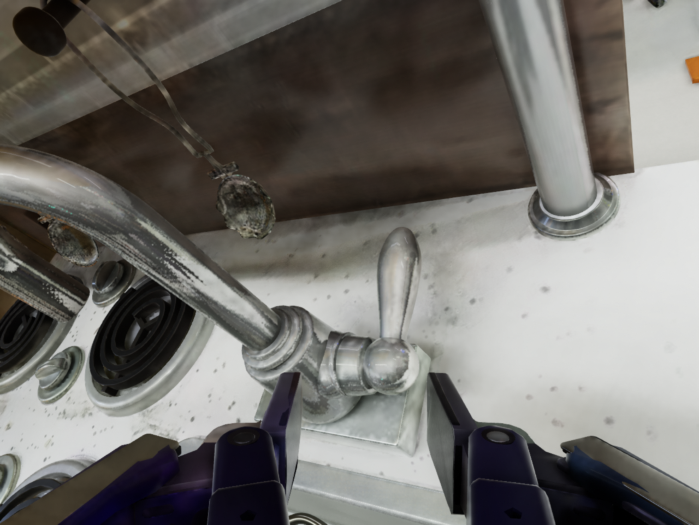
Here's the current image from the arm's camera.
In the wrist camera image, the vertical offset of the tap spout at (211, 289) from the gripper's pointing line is 3.1 cm up.
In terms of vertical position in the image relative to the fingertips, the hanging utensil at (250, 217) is further up.
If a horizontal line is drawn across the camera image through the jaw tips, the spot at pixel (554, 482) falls below it.
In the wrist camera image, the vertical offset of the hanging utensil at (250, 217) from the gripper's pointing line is 5.4 cm up.
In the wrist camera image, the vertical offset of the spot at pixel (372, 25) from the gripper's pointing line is 14.3 cm up.
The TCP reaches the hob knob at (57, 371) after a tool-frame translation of 25.6 cm left, 8.0 cm down and 24.2 cm forward.
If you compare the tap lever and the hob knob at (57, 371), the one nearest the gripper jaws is the tap lever.
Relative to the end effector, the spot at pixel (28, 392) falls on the left.
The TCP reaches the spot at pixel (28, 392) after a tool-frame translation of 29.9 cm left, 10.9 cm down and 26.5 cm forward.
